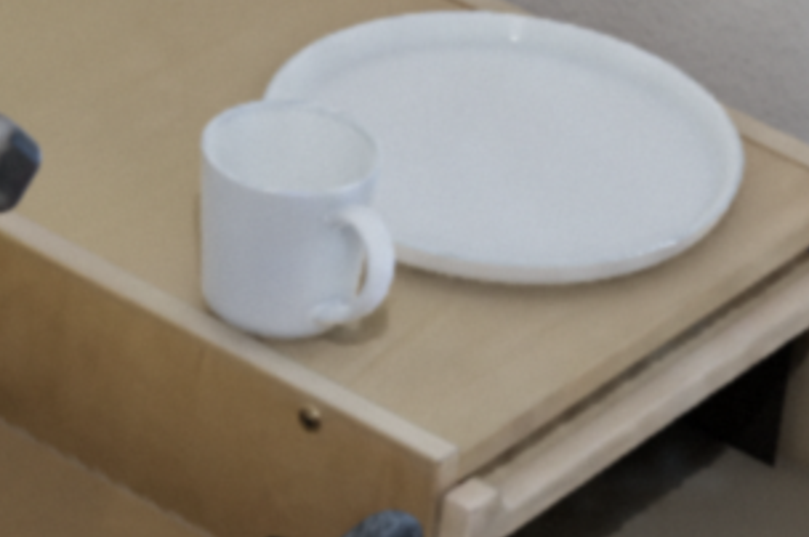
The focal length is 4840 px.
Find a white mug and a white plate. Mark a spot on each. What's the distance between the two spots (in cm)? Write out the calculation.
White mug: at (270, 285), depth ≈ 245.1 cm
White plate: at (653, 150), depth ≈ 267.0 cm
Offset across the image ≈ 21.2 cm
Depth offset = 267.0 − 245.1 = 21.9 cm
Total distance = √(offset across the image² + depth offset²) = √(21.2² + 21.9²) = 30.5 cm
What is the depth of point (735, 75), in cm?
284.9
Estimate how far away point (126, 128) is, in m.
2.640
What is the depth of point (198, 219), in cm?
257.3
